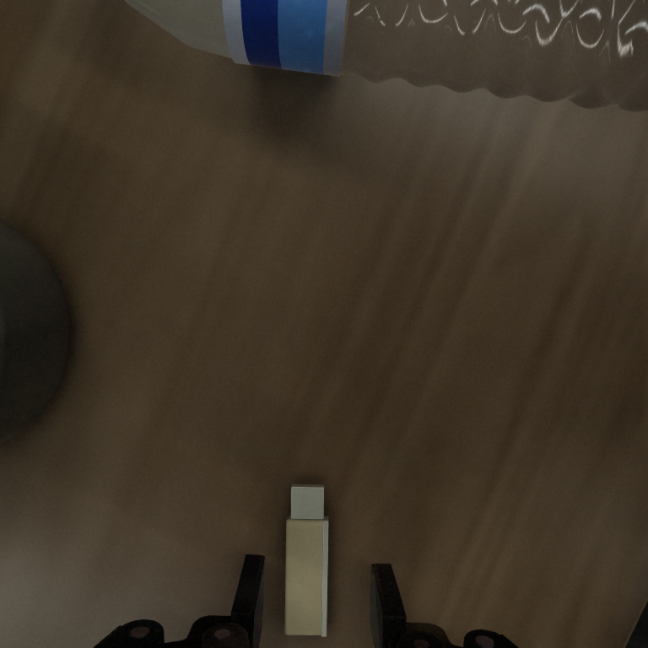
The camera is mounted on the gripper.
The actual distance between the memory stick at 299,558 and the spot at 100,164 is close to 0.159 m.
The actual distance between the spot at 28,242 and the spot at 71,349 is close to 0.040 m.
The actual distance between the spot at 204,483 and the spot at 366,404 is close to 0.067 m.
The actual distance between the spot at 228,387 and the spot at 29,261 is close to 0.079 m.
The memory stick at 299,558 sits 0.210 m from the camera.
Measured from the camera, the spot at 29,261 is 0.192 m away.
The camera depth at the spot at 71,349 is 0.211 m.
